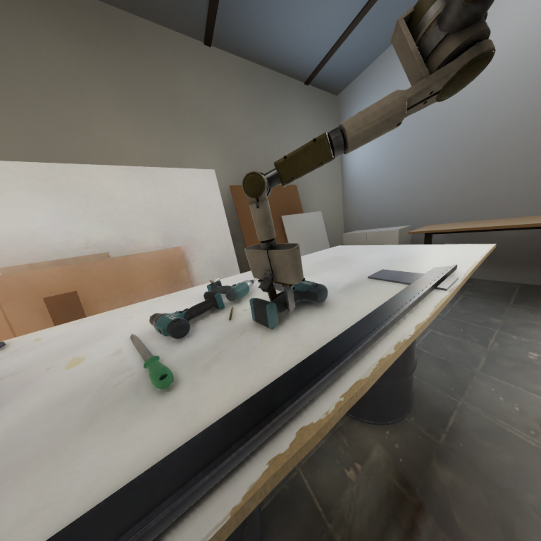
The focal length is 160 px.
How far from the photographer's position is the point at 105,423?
23.1cm

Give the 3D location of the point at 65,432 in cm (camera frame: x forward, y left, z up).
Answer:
(22.8, 29.6, -23.4)

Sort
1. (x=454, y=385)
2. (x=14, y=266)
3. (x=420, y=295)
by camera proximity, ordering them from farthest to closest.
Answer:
1. (x=14, y=266)
2. (x=454, y=385)
3. (x=420, y=295)

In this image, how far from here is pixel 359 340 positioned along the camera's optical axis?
278 millimetres

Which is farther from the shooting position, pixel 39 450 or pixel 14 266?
pixel 14 266

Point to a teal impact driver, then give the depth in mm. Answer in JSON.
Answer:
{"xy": [231, 294], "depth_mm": 557}

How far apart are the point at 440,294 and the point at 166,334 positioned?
724 millimetres

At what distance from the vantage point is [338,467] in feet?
2.337

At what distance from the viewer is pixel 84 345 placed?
460mm

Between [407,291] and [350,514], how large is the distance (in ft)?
2.900

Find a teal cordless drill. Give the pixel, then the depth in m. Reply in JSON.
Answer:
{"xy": [172, 327], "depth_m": 0.391}

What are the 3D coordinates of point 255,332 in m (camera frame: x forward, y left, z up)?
(0.384, 0.037, -0.152)

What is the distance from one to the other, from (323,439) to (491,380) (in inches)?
42.62

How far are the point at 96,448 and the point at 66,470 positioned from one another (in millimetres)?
24

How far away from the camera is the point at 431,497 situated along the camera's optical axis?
1.971ft

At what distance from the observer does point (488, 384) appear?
0.929 meters

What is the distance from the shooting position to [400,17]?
26.4 cm

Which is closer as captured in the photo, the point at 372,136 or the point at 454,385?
the point at 372,136

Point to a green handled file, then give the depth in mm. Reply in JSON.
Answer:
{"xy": [164, 375], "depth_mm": 276}

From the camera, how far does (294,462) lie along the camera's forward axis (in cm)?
16.9

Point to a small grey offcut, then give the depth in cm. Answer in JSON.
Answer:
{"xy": [399, 277], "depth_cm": 53.9}
